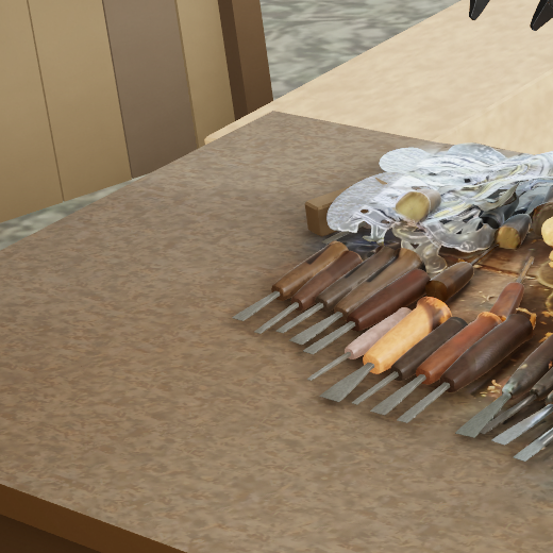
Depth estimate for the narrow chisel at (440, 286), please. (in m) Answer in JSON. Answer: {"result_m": 2.66}
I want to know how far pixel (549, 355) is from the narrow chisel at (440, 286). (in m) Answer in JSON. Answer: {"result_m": 0.24}
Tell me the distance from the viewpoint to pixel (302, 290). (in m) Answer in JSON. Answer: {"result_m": 2.69}
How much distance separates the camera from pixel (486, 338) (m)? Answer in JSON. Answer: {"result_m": 2.50}
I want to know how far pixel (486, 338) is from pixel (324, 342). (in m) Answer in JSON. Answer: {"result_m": 0.19}
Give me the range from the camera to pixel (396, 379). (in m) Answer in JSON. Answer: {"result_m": 2.50}
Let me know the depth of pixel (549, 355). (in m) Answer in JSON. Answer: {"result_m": 2.45}
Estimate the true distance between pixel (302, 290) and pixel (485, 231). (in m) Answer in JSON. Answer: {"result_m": 0.25}
